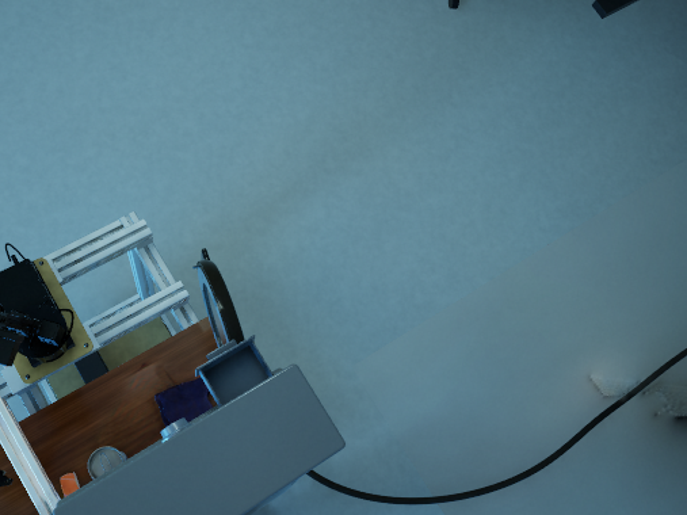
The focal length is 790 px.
Say which is nearer to the lens: the washing machine door at (222, 313) or the spot at (191, 384).

The washing machine door at (222, 313).

What's the spatial distance between the spot at (38, 393) and the washing machine door at (222, 313) (metres)?

Approximately 0.51 m.

If you measured from the camera, would the spot at (282, 373) or the spot at (50, 453) be closer?

The spot at (282, 373).

